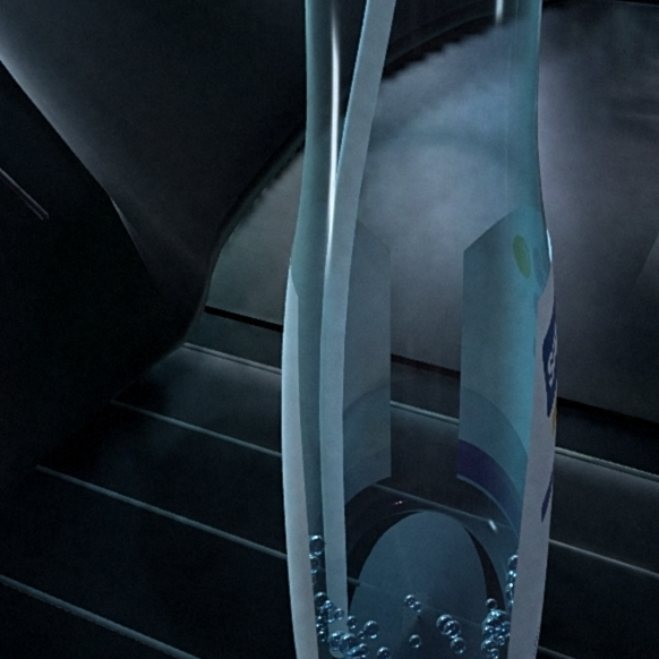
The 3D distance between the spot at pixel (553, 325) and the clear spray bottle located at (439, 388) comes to 3.0 cm.
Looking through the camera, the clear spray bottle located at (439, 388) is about 12.5 cm away.
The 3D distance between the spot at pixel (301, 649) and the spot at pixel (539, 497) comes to 5.6 cm.
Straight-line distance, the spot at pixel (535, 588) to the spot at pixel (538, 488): 2.4 cm.
